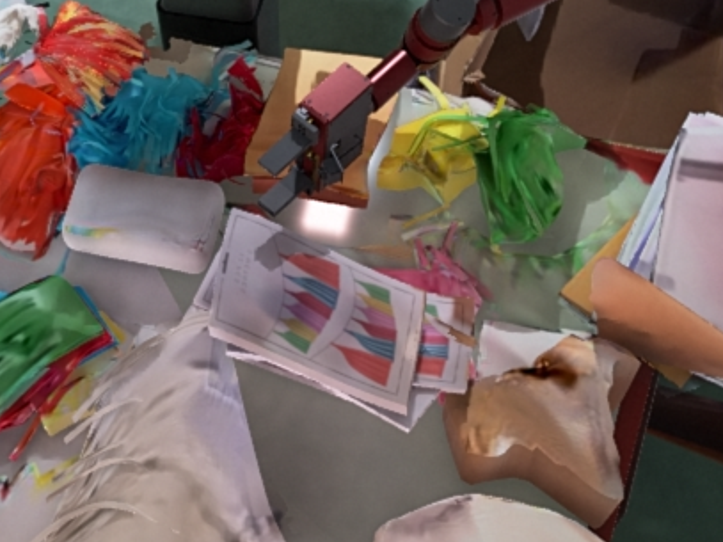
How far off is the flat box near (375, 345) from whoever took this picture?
Looking through the camera, the flat box near (375, 345) is about 1.35 m away.
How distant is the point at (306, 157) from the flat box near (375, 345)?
The point at (306, 157) lies at a distance from the flat box near (375, 345) of about 0.25 m.
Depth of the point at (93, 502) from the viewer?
The z-distance from the camera to the point at (93, 502) is 1.31 m.
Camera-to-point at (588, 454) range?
From the lens, the point at (588, 454) is about 1.33 m away.
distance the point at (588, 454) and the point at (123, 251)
The distance from the point at (588, 454) to the point at (123, 251) is 0.64 m.
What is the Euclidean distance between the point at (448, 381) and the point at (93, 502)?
The 3D distance between the point at (448, 381) and the point at (93, 502) comes to 0.43 m.
